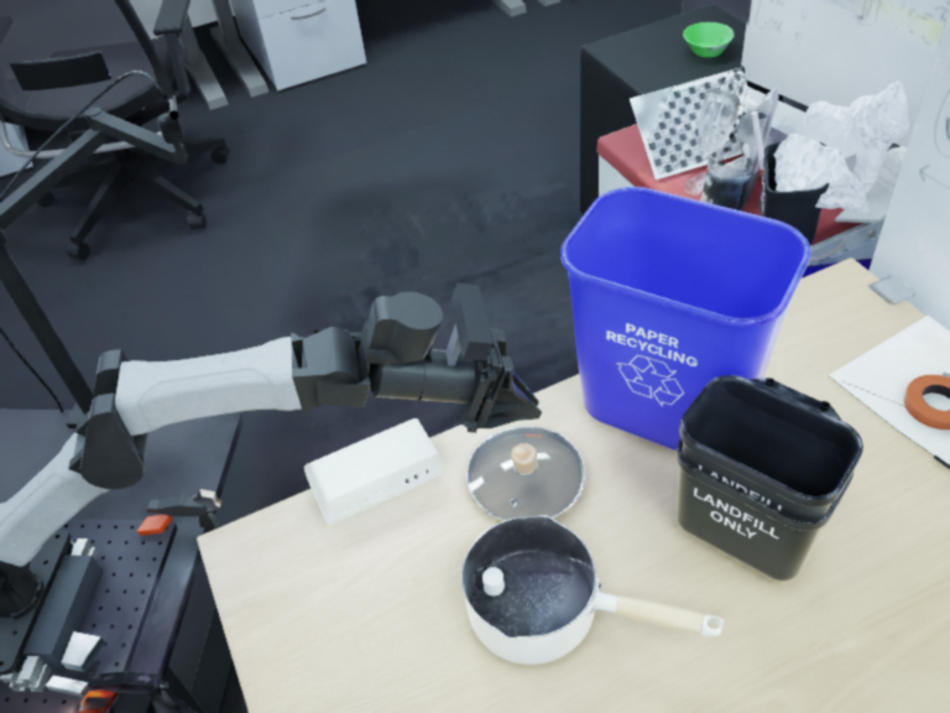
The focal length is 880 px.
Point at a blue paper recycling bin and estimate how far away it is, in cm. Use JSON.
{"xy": [676, 271], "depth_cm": 126.8}
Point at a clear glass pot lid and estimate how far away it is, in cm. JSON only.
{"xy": [546, 458], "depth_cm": 125.7}
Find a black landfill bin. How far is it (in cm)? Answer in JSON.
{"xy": [741, 437], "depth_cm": 114.5}
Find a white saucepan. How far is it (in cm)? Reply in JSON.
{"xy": [544, 547], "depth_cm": 117.1}
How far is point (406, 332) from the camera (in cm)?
88.9
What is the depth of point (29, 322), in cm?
128.2
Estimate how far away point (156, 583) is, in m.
1.220
